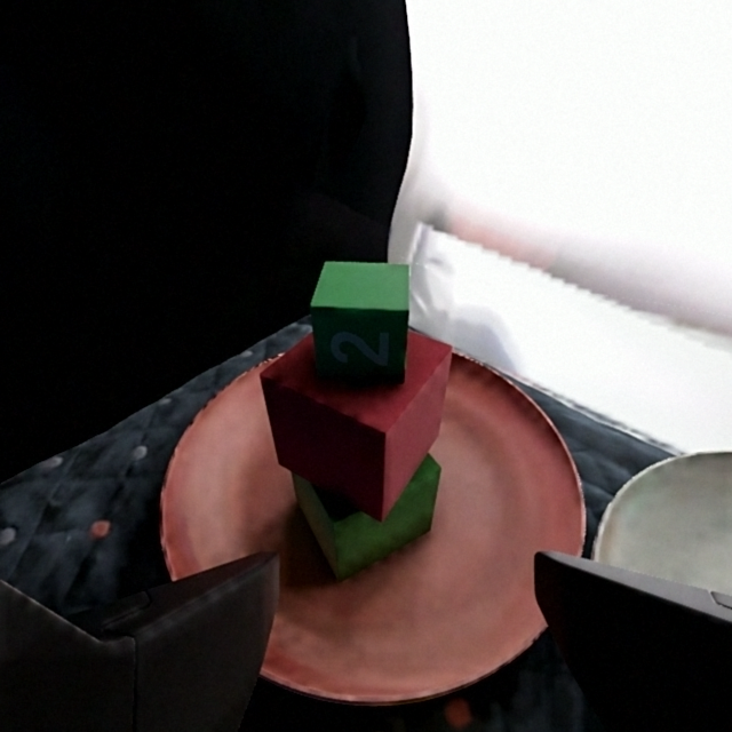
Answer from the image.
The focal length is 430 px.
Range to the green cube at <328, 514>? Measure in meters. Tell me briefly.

0.158 m.

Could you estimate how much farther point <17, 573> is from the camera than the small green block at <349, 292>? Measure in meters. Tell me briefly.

It's 0.070 m farther away.

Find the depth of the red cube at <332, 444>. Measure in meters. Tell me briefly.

0.143 m or so.

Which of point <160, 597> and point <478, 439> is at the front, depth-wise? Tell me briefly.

Point <160, 597>, I think.

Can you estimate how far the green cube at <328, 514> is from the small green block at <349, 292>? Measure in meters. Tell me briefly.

Just about 0.083 m.

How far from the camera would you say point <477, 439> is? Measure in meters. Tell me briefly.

The depth is 0.248 m.

